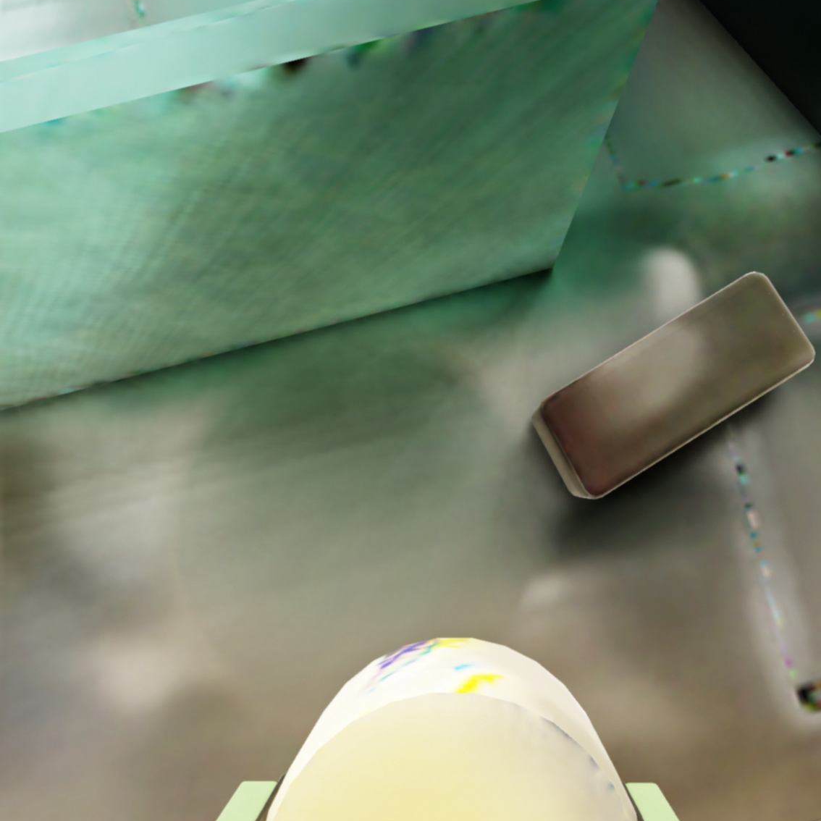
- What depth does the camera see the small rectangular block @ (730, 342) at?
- About 17.4 centimeters.
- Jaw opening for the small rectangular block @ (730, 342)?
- About 3.3 centimeters.
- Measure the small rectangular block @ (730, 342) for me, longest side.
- About 8.4 centimeters.
